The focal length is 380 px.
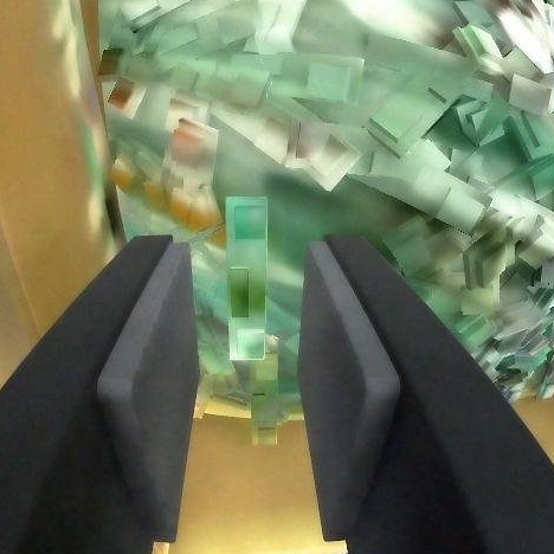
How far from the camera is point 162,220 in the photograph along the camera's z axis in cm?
9.4

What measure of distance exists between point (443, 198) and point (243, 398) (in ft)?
0.305

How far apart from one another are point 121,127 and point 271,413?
0.101 metres

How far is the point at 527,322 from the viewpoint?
79 millimetres

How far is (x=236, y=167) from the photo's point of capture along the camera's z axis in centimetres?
8.0

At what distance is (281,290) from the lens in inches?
3.61

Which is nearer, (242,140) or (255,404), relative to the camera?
(242,140)

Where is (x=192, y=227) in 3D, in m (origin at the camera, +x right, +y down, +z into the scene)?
(-0.019, -0.011, 0.086)

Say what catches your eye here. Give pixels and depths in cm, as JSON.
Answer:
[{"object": "green strip", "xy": [239, 294], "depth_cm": 8.4}]

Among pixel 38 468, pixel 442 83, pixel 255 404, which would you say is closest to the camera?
pixel 38 468

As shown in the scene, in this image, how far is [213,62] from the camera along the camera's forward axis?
71mm

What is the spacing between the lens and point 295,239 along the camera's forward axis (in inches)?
3.29

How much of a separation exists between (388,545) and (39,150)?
82 millimetres

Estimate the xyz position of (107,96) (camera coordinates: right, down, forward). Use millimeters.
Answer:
(-47, -53, 94)

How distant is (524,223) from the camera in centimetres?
6.8

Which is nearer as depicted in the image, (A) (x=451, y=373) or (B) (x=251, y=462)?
(A) (x=451, y=373)

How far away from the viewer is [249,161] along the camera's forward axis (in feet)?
0.255

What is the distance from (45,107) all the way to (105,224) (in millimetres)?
40
